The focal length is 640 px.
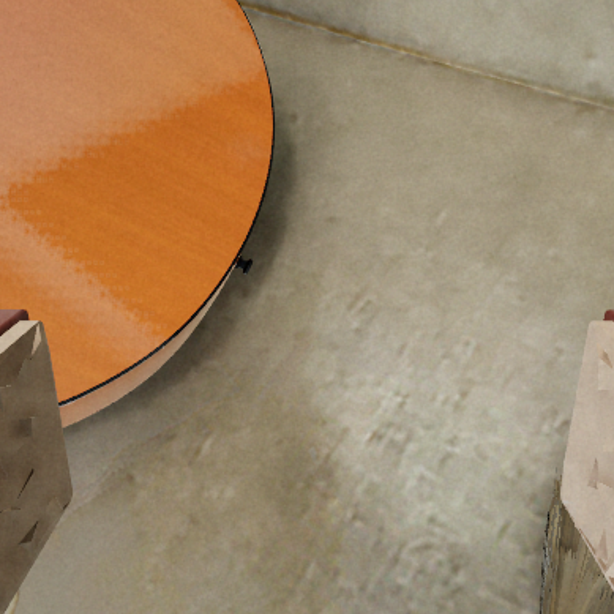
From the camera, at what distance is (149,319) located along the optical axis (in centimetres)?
38.1

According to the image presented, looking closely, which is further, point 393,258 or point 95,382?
point 393,258

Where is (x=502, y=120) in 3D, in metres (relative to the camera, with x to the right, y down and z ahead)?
(0.168, -0.159, 0.552)

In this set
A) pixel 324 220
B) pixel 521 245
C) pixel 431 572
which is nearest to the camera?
pixel 431 572

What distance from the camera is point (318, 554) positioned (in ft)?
1.331

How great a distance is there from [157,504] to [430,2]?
1.526ft

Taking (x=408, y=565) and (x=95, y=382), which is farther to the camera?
(x=408, y=565)

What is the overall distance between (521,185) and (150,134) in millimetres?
292

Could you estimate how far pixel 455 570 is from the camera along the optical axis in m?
0.388

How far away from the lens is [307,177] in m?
0.549

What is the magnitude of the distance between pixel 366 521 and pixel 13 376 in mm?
382

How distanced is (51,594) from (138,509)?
0.078 m

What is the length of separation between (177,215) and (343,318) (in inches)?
5.84

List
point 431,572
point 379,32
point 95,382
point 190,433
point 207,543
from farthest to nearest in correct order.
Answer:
1. point 379,32
2. point 190,433
3. point 207,543
4. point 431,572
5. point 95,382

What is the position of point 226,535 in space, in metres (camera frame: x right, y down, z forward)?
(-0.054, 0.154, 0.420)

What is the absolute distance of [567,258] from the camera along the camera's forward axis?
479mm

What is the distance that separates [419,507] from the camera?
409 millimetres

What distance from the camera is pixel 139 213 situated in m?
0.398

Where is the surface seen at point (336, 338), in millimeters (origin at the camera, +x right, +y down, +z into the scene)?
(23, 24, 474)

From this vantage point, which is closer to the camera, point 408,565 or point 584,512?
point 584,512

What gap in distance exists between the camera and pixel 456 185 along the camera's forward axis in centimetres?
52.5

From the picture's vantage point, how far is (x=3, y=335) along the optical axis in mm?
62

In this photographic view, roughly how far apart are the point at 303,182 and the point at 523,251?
0.190 metres
